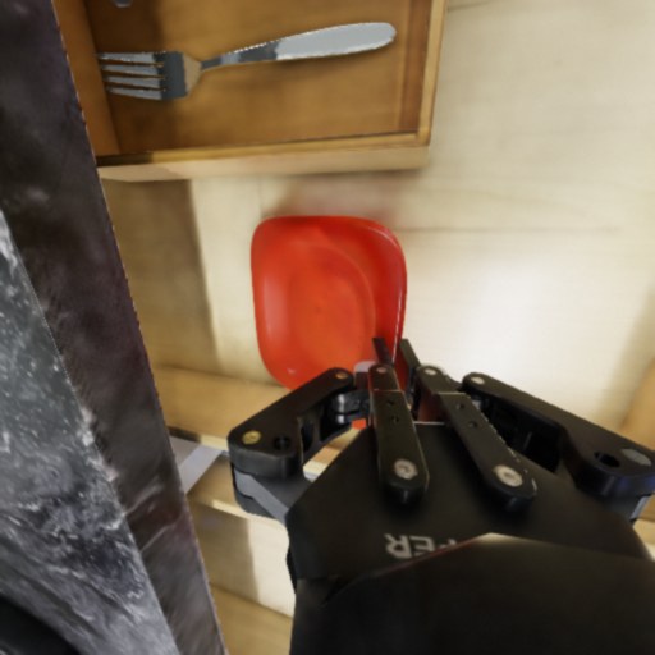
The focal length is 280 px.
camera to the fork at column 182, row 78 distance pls 19.5 cm
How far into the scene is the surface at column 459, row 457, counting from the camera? 8.1 cm
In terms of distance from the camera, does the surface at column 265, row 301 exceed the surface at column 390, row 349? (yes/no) yes
